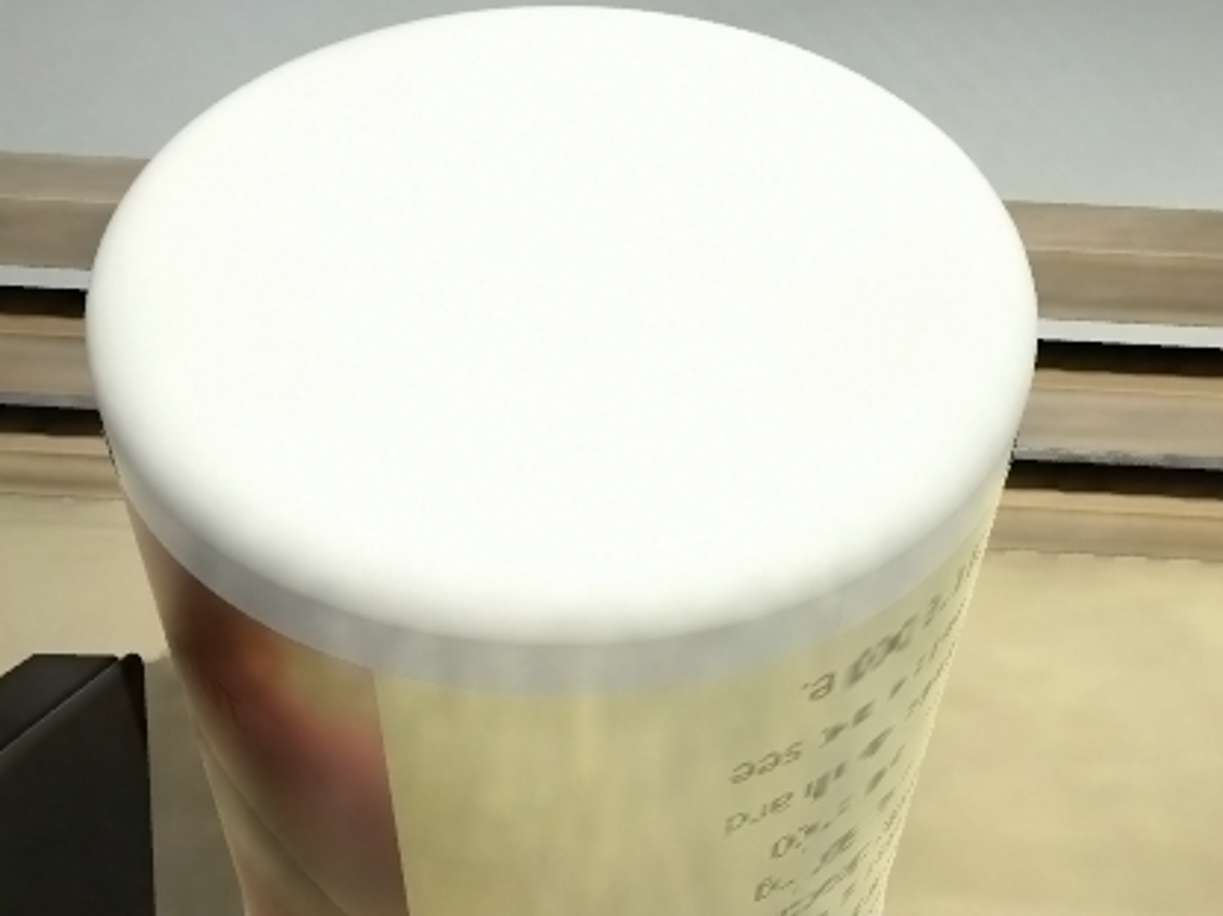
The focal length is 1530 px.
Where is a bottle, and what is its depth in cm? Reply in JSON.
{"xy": [676, 513], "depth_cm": 7.2}
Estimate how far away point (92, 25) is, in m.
0.296
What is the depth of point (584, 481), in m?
0.073
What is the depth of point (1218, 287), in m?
0.166
